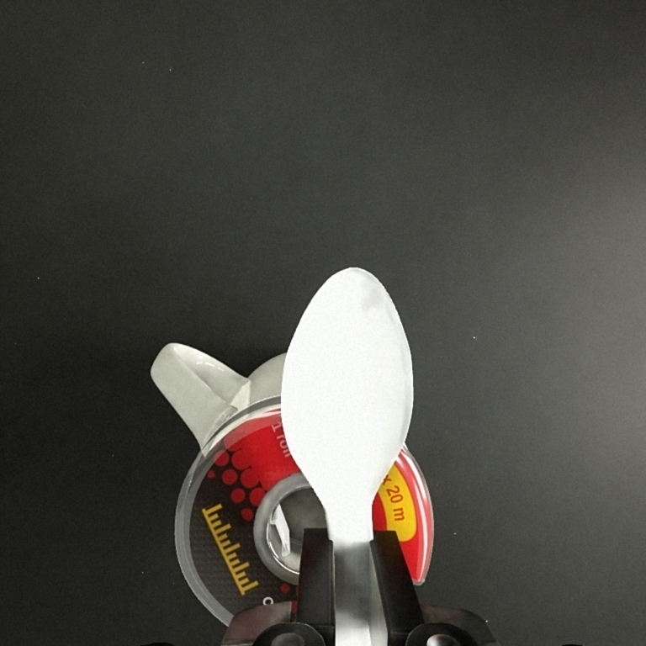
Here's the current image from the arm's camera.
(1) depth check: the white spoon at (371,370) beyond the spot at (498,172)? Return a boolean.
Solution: false
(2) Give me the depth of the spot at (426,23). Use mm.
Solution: Looks like 273 mm.
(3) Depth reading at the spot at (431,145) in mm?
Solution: The spot at (431,145) sits about 273 mm away.
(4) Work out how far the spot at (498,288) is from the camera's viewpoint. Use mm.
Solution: Its depth is about 274 mm.
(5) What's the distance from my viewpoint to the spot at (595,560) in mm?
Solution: 276 mm or so.
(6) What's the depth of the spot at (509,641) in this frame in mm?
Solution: 274 mm, roughly.
